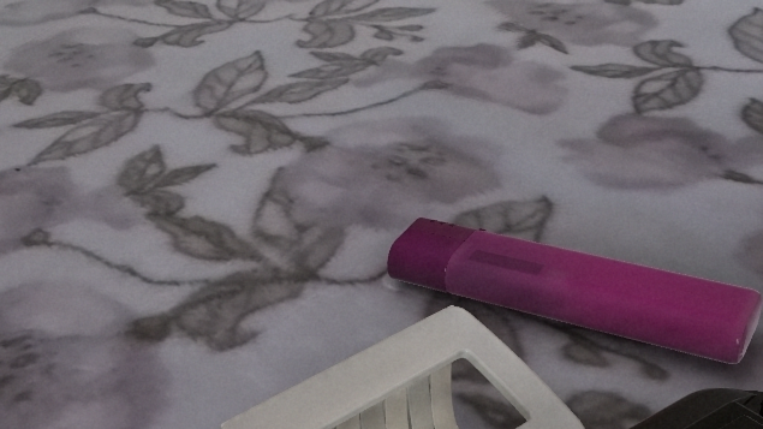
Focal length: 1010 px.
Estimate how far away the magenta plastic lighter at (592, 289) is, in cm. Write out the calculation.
True span ≈ 8.2 cm
Edge pixels: (395, 240), (755, 330)
Apparent span = √((755 - 395)² + (330 - 240)²) = 371 px
Distance = focal length × true span / apparent span = 1010 × 8.2 / 371 = 22.3 cm
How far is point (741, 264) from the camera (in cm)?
24.2
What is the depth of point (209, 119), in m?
0.348
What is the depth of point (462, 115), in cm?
32.9
